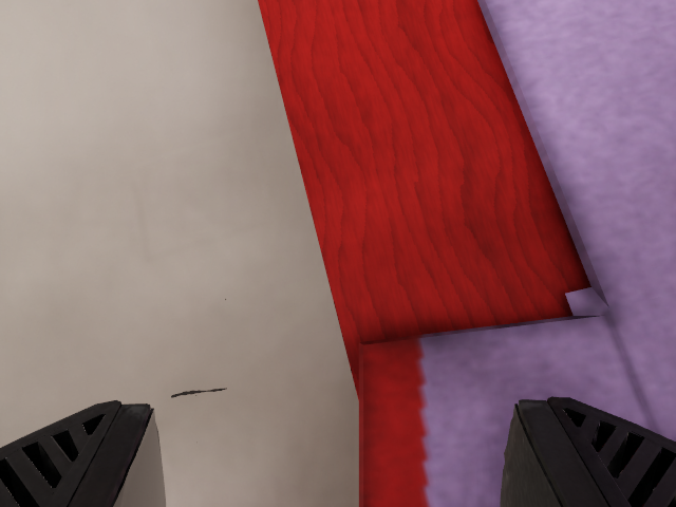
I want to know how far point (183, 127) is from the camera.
11.4 inches.
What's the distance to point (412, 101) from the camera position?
6.0 inches.
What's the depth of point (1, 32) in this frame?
13.0 inches.
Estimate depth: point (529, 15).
6.0 inches.
